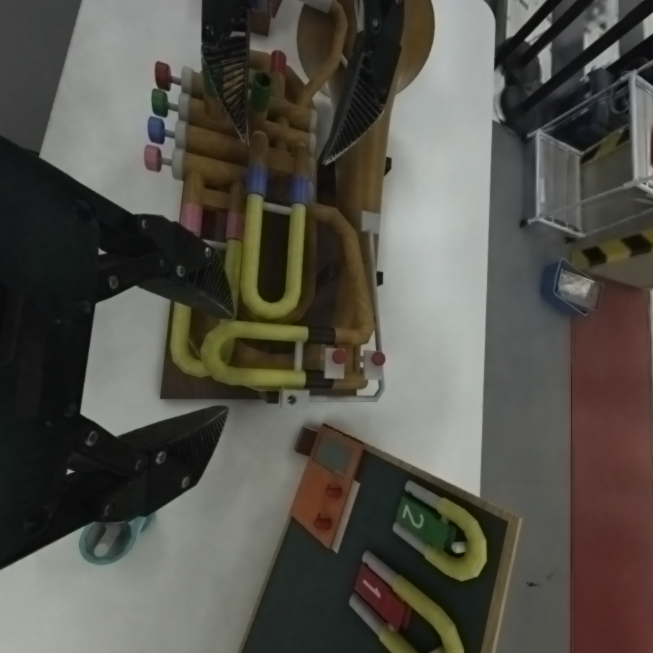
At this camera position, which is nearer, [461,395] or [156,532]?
[156,532]

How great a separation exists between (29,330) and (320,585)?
340 millimetres

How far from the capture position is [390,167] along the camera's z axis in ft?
1.158

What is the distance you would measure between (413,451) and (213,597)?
288 mm

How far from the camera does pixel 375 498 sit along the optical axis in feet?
0.946

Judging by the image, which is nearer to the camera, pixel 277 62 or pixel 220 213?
pixel 277 62

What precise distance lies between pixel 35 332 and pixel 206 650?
43.1 centimetres

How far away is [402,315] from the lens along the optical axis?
44.1cm

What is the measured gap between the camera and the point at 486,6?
574mm

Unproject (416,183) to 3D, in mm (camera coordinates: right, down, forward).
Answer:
(143, -225, 475)

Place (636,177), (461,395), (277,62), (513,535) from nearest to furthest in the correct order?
(513,535)
(277,62)
(461,395)
(636,177)

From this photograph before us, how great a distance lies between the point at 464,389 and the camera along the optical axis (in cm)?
46.5

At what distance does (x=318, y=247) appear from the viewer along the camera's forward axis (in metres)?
0.395

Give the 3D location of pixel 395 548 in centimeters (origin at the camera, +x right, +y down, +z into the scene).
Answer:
(6.0, 19.0, 25.7)

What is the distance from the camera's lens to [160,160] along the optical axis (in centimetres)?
23.5

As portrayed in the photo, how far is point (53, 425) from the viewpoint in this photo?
0.066 m

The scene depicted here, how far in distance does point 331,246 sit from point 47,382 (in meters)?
0.364
